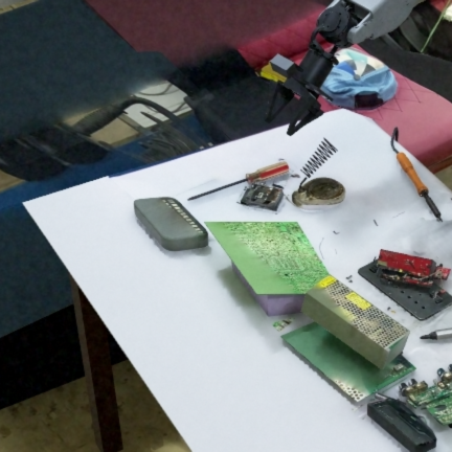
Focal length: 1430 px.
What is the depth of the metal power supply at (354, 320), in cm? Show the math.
Physical size ≈ 18.2 cm
Endpoints: (310, 288), (399, 353)
Size in pixels = √((399 - 310)² + (353 - 288)²) = 110 px
Depth = focal length × physical size / size in pixels = 1430 × 18.2 / 110 = 236.6 cm
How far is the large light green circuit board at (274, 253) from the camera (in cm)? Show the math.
Physical size ≈ 14.8 cm
Endpoints: (239, 276), (305, 234)
Size in pixels = √((305 - 239)² + (276 - 234)²) = 78 px
Depth = focal length × physical size / size in pixels = 1430 × 14.8 / 78 = 271.3 cm
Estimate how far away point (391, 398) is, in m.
2.328
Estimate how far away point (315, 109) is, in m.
2.671
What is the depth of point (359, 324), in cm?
234.9
